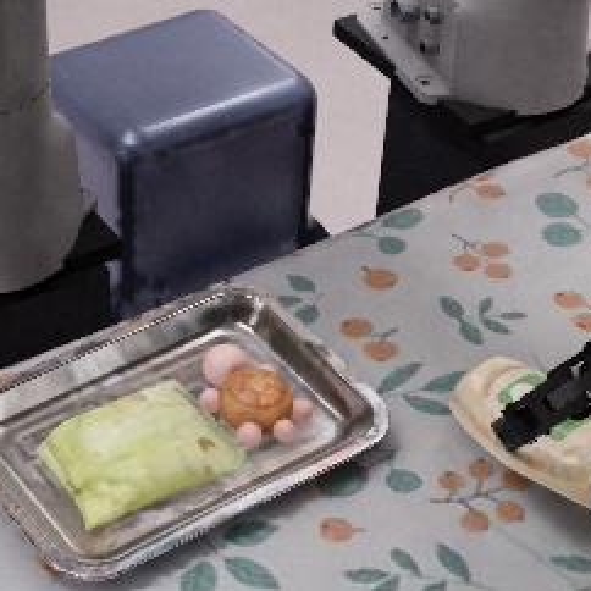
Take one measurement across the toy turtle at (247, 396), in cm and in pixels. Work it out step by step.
True size ≈ 8.4 cm
Edge pixels: (205, 357), (292, 439)
Size in pixels = √((292 - 205)² + (439 - 357)²) = 120 px
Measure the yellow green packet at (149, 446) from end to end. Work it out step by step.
True size ≈ 11.3 cm
Edge pixels: (61, 481), (216, 420)
Size in pixels = √((216 - 61)² + (481 - 420)²) = 167 px
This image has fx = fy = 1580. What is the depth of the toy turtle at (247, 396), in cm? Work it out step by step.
Distance = focal length · true size / size in pixels = 1580 · 8.4 / 120 = 110.6 cm
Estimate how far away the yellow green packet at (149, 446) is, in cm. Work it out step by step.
Distance = focal length · true size / size in pixels = 1580 · 11.3 / 167 = 106.9 cm
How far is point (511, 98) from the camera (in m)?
1.328
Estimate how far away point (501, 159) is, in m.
1.342
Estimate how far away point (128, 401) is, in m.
1.049
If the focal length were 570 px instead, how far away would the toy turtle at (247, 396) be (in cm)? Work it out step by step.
Distance = focal length · true size / size in pixels = 570 · 8.4 / 120 = 39.9 cm
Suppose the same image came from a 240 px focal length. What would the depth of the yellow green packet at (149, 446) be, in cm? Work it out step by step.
Distance = focal length · true size / size in pixels = 240 · 11.3 / 167 = 16.2 cm
